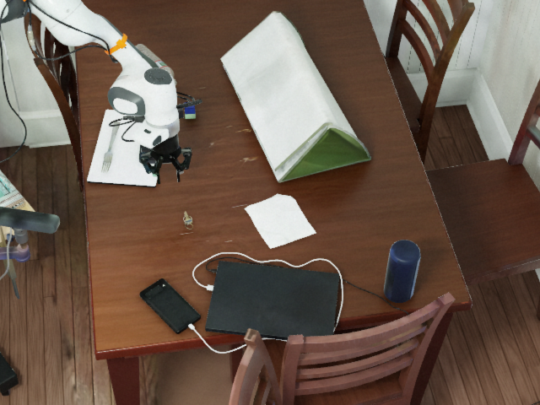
From this vantage point, how far off is the black laptop at column 300, row 311? Use metres.
2.70 m
What is the direct line distance between the white napkin at column 286, row 224 and the black laptop at column 300, row 311? Use metres.
0.32 m
Between the dark cylinder speaker at column 398, row 288 and the black phone at column 172, row 309, how far is it? Use metres.
0.59 m
From where the camera sits, does the black phone at column 172, row 309 lie nearer than the chair at column 484, row 237? Answer yes or no.
yes
Need to know the nearer one: pixel column 430, row 294 or pixel column 504, row 224.
pixel column 430, row 294
please estimate depth for the white napkin at column 286, row 224
Use metres.
2.92 m
What's the length of the vector from pixel column 292, row 294 to the chair at column 484, row 237? Use metres.
0.86 m
